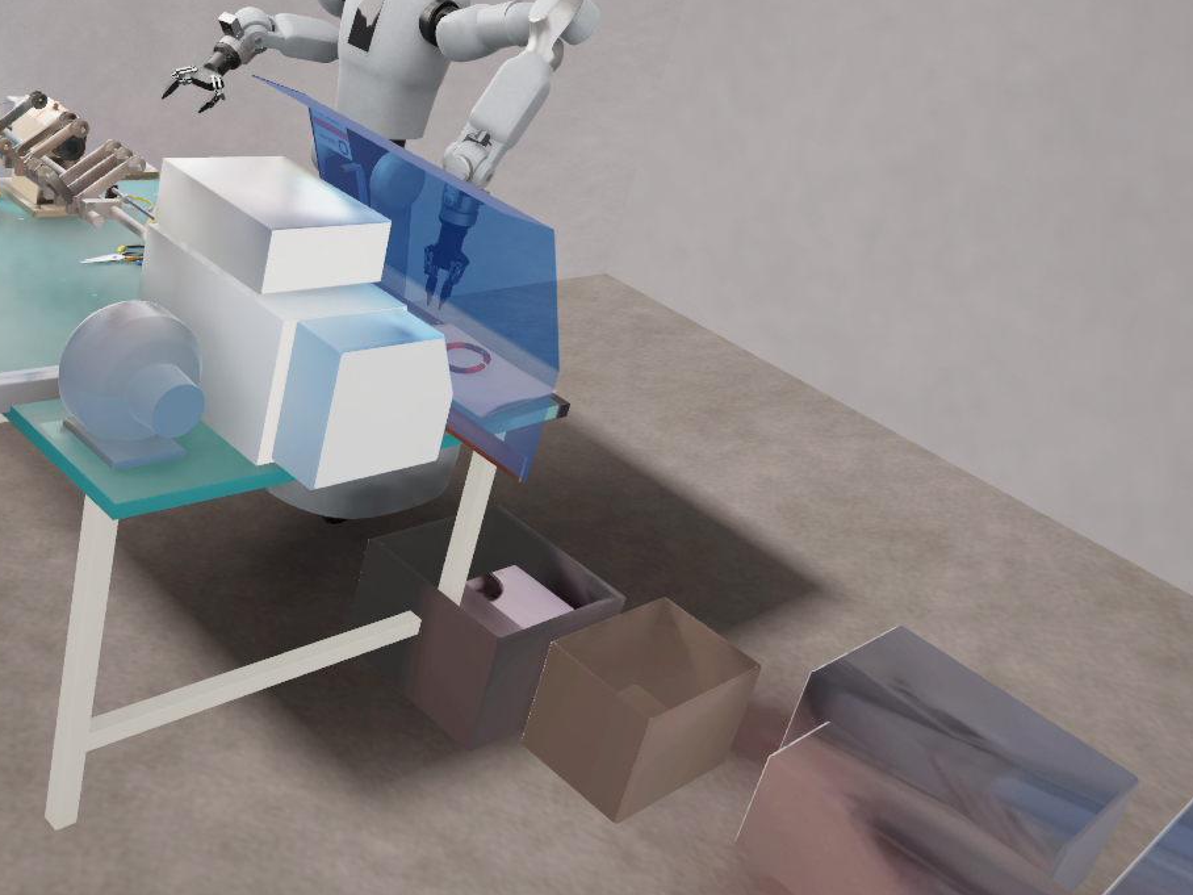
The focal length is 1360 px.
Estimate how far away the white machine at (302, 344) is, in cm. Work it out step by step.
True size ≈ 59.5 cm
Edge pixels: (216, 157), (364, 478)
Apparent size = √((364 - 216)² + (478 - 157)²) = 353 px
Distance = focal length × true size / apparent size = 1360 × 59.5 / 353 = 229.2 cm
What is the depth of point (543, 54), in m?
2.627
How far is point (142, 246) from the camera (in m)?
2.842
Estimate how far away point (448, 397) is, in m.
2.242
